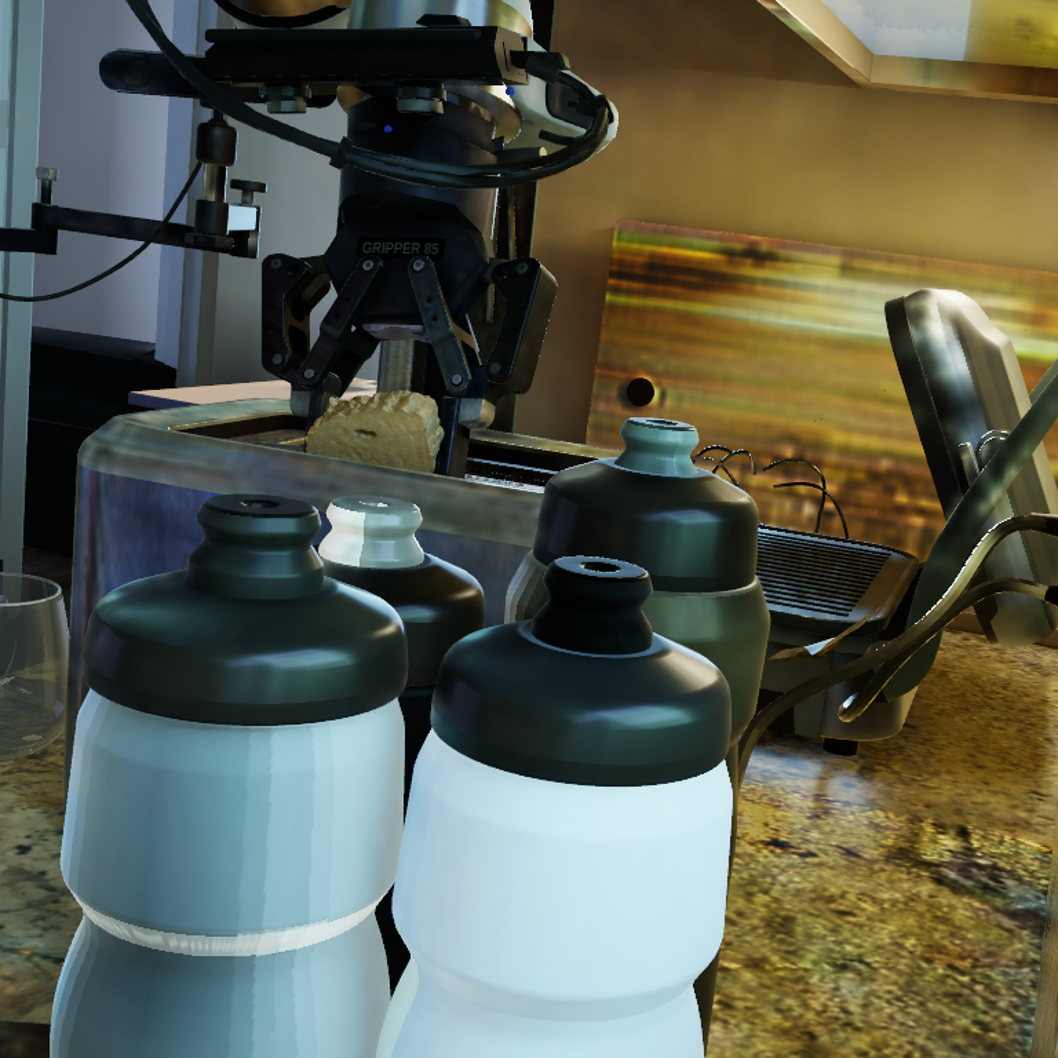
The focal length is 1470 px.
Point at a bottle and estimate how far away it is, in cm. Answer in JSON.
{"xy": [504, 889], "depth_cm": 29.6}
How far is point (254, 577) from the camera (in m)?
0.313
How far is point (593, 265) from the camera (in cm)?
145.7
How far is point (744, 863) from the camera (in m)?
0.755
